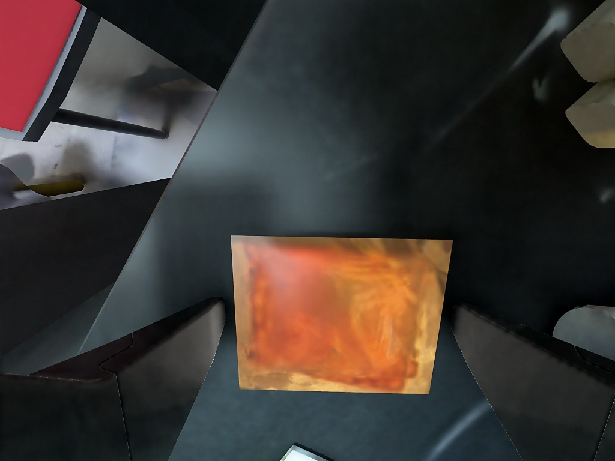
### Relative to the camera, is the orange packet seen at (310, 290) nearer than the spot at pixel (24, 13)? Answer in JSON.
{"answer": true}

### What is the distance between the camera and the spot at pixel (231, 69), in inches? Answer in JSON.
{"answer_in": 3.5}

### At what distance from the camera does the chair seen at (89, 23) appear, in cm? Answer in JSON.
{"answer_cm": 37.0}

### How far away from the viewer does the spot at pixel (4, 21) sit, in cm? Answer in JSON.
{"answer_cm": 35.6}

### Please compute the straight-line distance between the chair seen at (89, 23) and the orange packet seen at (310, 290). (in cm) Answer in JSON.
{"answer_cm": 47.7}

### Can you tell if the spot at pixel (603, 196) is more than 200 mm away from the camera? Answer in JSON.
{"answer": false}

